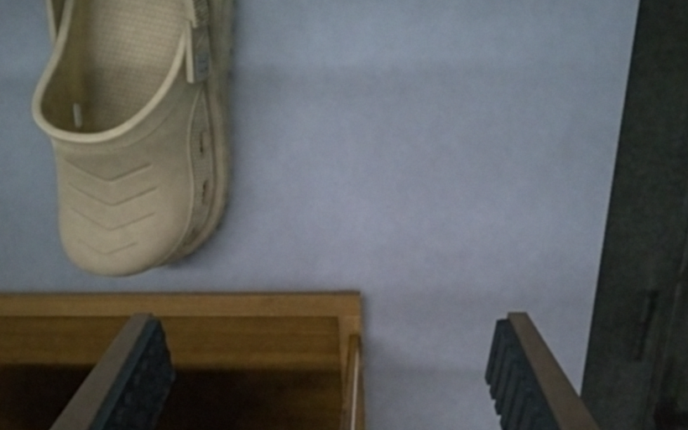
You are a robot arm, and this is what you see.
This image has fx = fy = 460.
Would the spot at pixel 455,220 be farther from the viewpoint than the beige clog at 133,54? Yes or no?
Yes.
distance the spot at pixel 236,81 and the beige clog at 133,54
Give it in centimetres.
Roughly 6.9 cm.
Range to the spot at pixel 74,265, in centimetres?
Roughly 40.4 cm.
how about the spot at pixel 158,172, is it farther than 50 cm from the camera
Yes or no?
No.
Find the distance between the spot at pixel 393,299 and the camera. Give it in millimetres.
Roughly 393 mm.
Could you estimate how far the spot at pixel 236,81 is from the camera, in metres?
Roughly 0.339 m.
